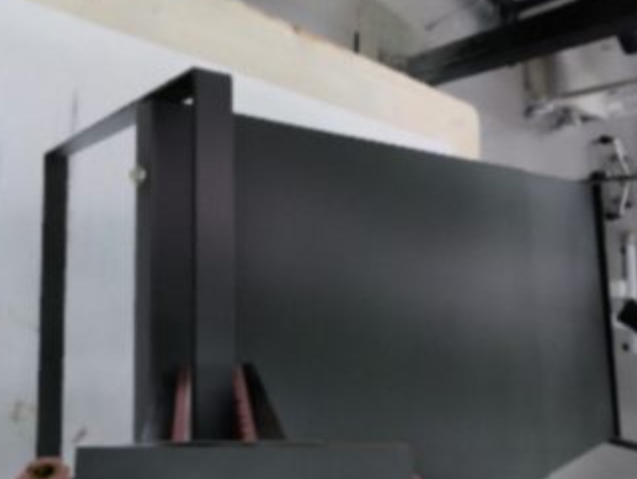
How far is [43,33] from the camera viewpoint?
14.44 inches

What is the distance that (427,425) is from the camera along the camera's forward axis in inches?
11.74

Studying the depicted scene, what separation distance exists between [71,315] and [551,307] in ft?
1.20

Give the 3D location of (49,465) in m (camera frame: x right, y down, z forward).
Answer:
(-0.056, 0.046, 0.097)

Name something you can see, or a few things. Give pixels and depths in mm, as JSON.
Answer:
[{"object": "black metal shelf stand", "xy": [401, 251], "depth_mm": 287}]

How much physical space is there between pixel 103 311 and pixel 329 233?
261 mm

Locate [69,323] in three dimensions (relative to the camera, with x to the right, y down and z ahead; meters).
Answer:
(-0.210, 0.070, 0.387)

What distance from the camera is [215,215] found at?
15.3 centimetres

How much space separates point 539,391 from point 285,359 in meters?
0.24

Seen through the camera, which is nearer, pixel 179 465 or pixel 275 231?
pixel 179 465

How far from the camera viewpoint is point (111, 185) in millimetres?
415

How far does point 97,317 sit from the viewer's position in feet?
1.33

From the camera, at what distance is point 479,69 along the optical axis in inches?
65.98

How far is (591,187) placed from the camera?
0.50 metres

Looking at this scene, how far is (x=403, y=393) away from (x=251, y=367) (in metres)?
0.14

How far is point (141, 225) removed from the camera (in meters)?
0.17
